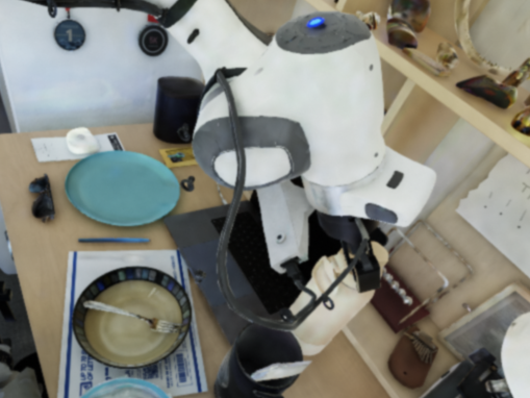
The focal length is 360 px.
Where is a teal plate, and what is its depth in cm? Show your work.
Location: (101, 190)
Edge pixels: (64, 188), (179, 188)
Span in the image = 179 - 64 = 115 px
Real span: about 26.7 cm
Distance = focal length * real span / span in the image = 360 * 26.7 / 115 = 83.6 cm
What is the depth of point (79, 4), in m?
0.302
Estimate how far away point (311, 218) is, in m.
0.778
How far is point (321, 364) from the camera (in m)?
0.721
